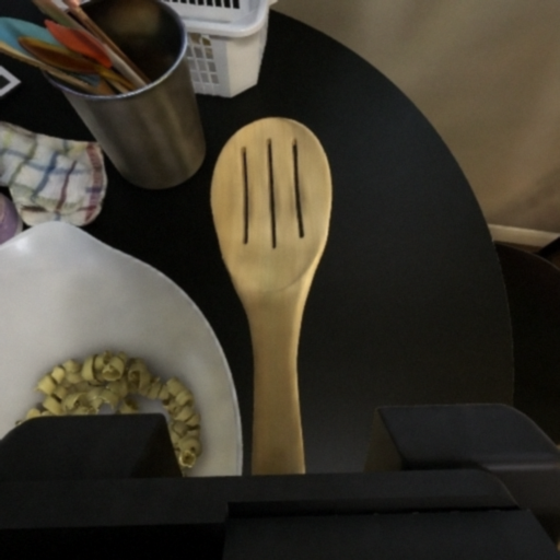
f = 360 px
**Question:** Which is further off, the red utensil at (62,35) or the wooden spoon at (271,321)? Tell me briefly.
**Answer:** the red utensil

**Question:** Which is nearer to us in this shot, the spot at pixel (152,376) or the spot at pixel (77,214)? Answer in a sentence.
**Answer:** It's the spot at pixel (152,376).

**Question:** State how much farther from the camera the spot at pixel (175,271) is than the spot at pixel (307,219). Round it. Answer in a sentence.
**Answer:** That's about 27 cm.

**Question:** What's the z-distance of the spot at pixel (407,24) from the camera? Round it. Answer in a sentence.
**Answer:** That's 67 cm.

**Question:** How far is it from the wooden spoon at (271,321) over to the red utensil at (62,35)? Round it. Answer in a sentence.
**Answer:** The distance is about 35 cm.

